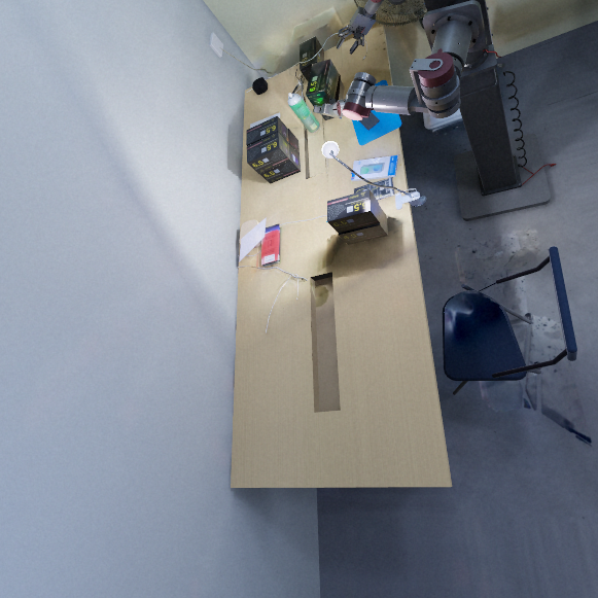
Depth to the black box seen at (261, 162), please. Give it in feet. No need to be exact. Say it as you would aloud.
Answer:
Seven feet
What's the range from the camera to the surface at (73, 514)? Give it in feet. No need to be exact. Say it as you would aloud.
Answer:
Four feet
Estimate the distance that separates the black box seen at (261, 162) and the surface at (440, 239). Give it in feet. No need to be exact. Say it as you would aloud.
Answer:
Four feet
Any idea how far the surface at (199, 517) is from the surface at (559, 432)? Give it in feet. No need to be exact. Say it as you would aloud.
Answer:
Five feet
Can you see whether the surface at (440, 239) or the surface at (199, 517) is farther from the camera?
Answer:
The surface at (440, 239)
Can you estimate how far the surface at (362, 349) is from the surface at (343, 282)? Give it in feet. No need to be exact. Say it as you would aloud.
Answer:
One foot
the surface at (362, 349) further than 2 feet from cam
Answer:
Yes
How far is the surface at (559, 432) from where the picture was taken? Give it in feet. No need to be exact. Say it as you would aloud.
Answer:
Six feet
